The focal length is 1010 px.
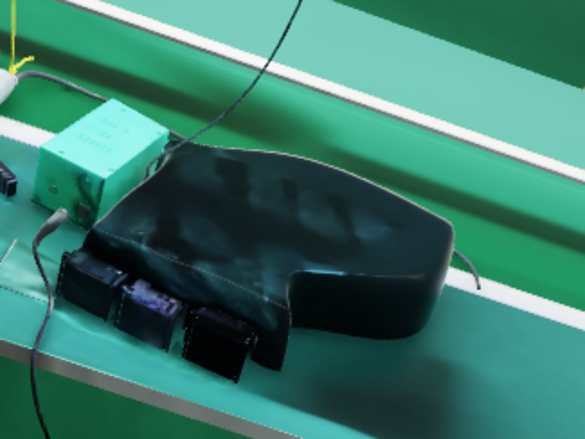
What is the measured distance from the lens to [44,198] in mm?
1384

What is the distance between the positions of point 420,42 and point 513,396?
101.3 centimetres

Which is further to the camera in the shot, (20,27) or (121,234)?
(20,27)

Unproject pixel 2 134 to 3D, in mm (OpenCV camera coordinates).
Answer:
(-418, -125, 1506)

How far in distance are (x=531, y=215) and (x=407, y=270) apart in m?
0.484

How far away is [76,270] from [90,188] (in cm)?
14.5

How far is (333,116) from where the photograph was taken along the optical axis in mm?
1813

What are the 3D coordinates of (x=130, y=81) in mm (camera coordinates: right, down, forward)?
(-271, -232, 1725)

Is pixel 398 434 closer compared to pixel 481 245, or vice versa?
pixel 398 434

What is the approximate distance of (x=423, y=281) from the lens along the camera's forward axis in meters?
1.330

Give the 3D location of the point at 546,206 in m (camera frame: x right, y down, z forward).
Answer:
(0.449, -0.024, 1.760)

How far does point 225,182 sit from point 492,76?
93.0 centimetres

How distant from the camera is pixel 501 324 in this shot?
1.450m

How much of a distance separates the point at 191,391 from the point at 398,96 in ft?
2.942

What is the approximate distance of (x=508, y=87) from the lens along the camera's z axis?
208.1 centimetres

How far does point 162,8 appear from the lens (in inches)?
76.72

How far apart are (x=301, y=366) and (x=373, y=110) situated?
0.710 meters

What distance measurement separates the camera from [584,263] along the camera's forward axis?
1.646 meters

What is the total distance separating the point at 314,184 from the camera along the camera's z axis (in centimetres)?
140.7

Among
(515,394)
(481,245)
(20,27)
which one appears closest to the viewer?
(515,394)

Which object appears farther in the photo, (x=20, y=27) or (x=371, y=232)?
(x=20, y=27)

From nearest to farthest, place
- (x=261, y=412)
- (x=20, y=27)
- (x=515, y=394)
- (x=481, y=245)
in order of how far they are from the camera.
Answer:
(x=261, y=412) < (x=515, y=394) < (x=481, y=245) < (x=20, y=27)

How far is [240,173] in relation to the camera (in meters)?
1.387
